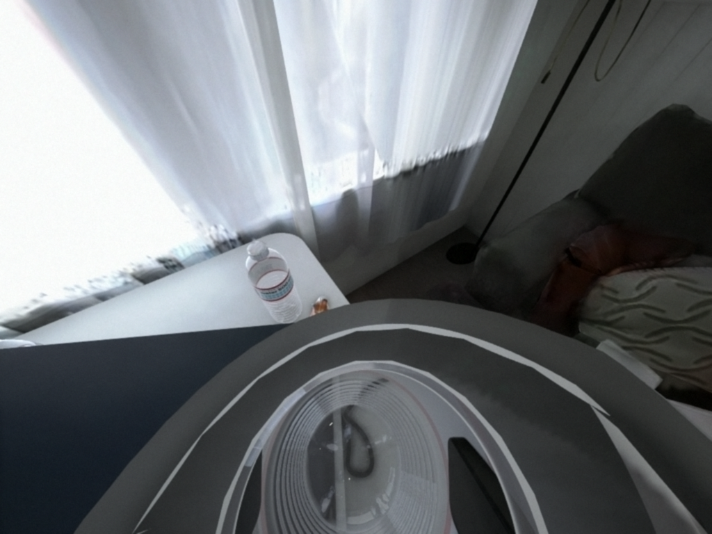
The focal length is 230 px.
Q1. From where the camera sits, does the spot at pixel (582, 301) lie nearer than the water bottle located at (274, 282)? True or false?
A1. False.

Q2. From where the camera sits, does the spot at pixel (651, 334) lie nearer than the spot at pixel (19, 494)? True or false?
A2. False.

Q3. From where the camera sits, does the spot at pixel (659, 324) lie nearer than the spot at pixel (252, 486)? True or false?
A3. False.

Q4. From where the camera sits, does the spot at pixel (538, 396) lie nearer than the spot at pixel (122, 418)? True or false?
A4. True.

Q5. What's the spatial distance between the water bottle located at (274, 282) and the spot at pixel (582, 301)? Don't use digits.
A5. Ninety-six centimetres.

